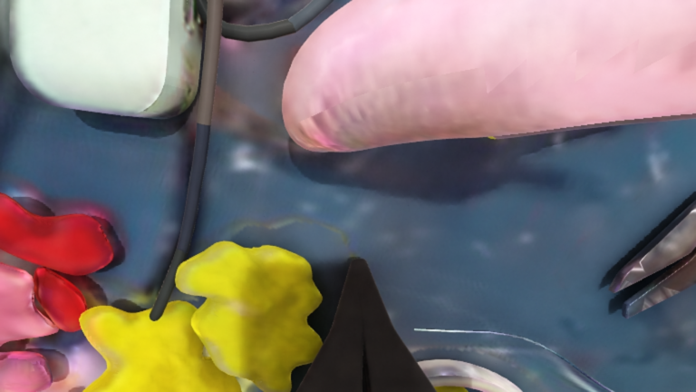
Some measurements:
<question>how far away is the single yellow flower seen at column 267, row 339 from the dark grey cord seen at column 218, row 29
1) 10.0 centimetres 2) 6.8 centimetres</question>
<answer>1</answer>
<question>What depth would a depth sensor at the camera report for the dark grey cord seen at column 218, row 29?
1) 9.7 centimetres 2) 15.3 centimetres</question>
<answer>1</answer>
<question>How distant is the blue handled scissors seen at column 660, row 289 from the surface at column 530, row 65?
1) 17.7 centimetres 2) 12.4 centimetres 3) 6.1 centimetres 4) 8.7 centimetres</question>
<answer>2</answer>
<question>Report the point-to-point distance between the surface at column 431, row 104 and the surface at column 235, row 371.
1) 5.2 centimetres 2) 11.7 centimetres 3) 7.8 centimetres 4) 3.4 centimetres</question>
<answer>2</answer>
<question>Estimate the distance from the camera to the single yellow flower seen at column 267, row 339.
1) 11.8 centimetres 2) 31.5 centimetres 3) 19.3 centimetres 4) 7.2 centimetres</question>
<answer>1</answer>
